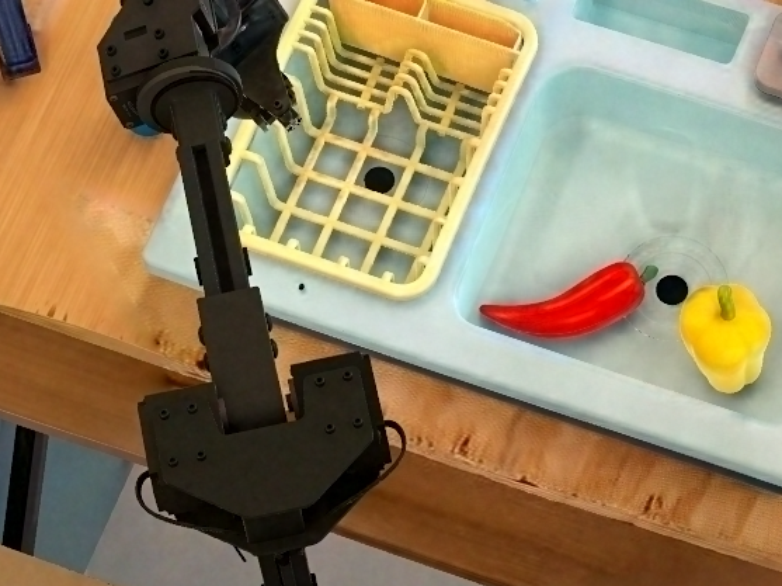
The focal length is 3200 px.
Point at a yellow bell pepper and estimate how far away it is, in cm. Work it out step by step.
Position in the image: (727, 360)
Edges: (692, 356), (763, 310)
Apparent span = √((763 − 692)² + (356 − 310)²) = 85 px
Actual span ≈ 4.4 cm
Distance from the camera = focal length × actual span / apparent span = 3200 × 4.4 / 85 = 165.6 cm
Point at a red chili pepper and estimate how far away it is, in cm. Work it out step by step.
Position in the image: (608, 293)
Edges: (568, 289), (582, 334)
Apparent span = √((582 − 568)² + (334 − 289)²) = 47 px
Actual span ≈ 2.5 cm
Distance from the camera = focal length × actual span / apparent span = 3200 × 2.5 / 47 = 170.2 cm
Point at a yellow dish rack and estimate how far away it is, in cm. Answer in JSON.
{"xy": [493, 65], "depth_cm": 175.5}
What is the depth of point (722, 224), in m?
1.761
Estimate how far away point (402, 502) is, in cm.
174.4
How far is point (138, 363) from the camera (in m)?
1.789
